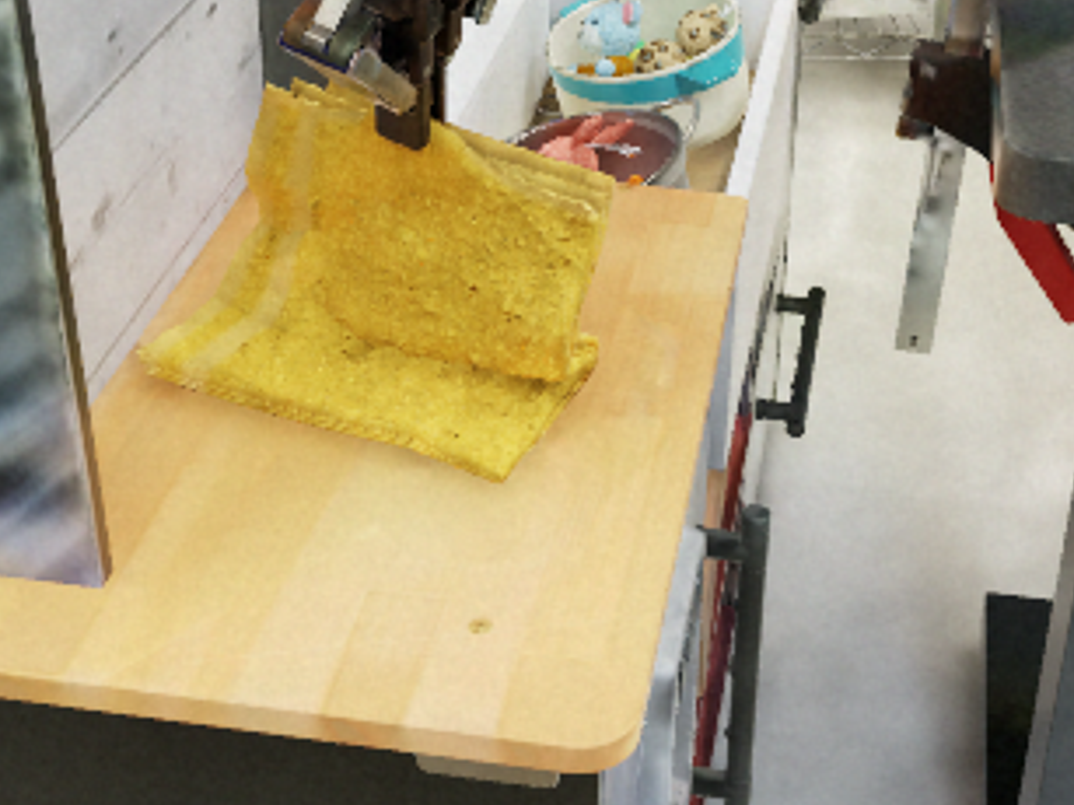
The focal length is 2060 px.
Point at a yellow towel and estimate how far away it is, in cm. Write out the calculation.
Location: (320, 334)
Opposite edges: (252, 232), (597, 349)
Size in the image = √((597 - 252)² + (349 - 232)²) = 364 px
Real size ≈ 16.1 cm
Depth = focal length · real size / size in the image = 2060 · 16.1 / 364 = 91.1 cm
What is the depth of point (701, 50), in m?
1.26
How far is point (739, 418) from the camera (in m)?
1.48
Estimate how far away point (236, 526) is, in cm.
78.0
